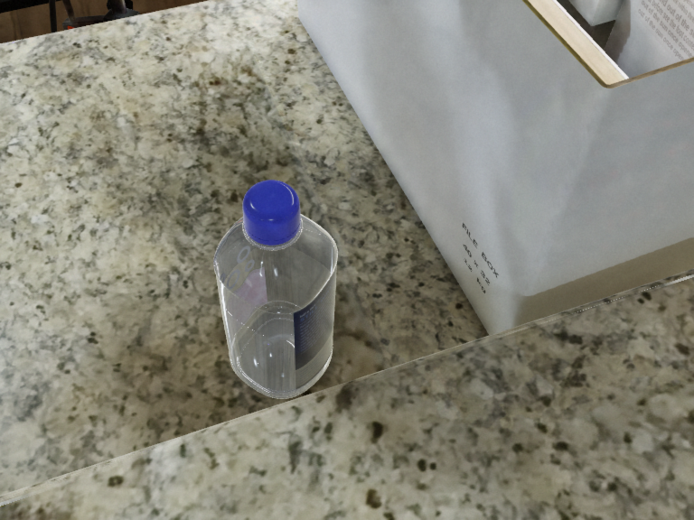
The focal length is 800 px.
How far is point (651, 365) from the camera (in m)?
0.437
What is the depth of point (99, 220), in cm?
61.8
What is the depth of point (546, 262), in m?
0.462
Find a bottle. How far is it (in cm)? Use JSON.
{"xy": [280, 281], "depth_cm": 43.0}
